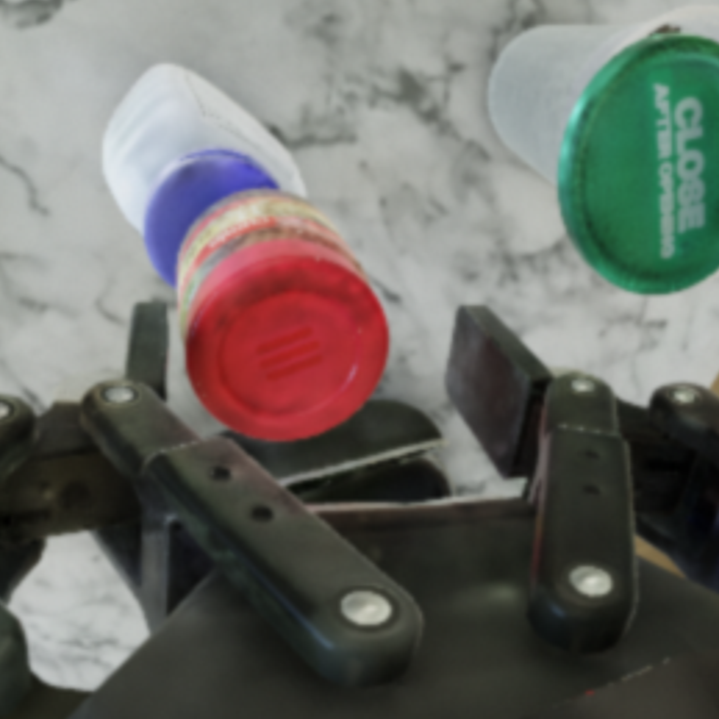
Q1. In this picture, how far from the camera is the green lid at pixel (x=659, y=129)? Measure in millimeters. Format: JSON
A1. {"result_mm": 233}

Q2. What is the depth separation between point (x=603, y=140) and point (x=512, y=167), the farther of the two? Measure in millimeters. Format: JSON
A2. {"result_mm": 136}

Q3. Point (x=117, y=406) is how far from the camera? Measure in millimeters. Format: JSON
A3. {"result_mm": 113}

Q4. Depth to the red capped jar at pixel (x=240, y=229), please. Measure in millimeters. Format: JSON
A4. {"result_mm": 175}

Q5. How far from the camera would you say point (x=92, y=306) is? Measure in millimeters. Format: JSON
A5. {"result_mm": 349}

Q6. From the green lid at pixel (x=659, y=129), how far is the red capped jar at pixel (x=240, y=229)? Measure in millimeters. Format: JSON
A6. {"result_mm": 141}

